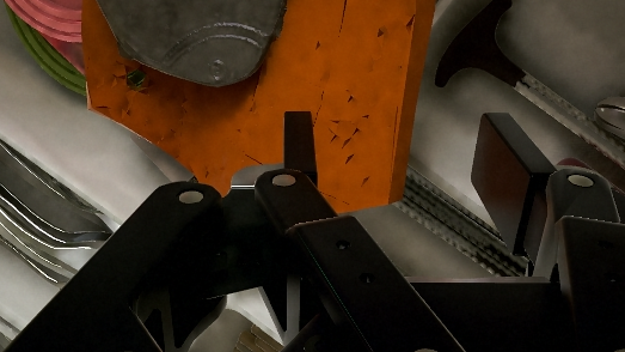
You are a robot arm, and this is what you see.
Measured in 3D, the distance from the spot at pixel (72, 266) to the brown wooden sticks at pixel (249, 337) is 109 mm.
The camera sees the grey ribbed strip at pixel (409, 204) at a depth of 284 mm.
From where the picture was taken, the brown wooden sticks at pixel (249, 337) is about 362 mm away.
